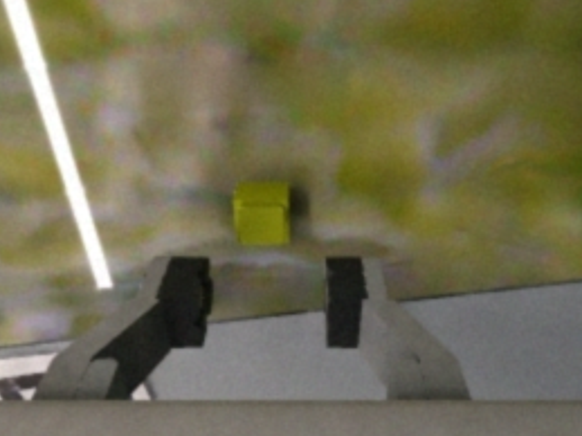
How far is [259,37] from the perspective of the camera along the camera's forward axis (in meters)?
0.110

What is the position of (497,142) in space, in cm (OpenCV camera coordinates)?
(6.0, -2.3, 12.7)

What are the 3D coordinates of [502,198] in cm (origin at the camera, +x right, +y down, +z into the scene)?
(6.6, -0.7, 13.9)

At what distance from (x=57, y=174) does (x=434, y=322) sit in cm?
13.7

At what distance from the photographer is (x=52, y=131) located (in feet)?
0.416

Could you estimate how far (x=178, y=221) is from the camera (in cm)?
14.6

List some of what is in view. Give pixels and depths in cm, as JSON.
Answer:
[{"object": "yellow-green toy block", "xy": [264, 198], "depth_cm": 12.9}]

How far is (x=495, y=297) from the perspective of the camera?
163 millimetres

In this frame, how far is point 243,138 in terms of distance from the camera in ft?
0.418

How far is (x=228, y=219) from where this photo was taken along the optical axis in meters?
0.145

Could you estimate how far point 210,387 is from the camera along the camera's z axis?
0.195 metres

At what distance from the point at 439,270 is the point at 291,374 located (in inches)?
2.91

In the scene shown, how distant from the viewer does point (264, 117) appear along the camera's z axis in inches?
4.86
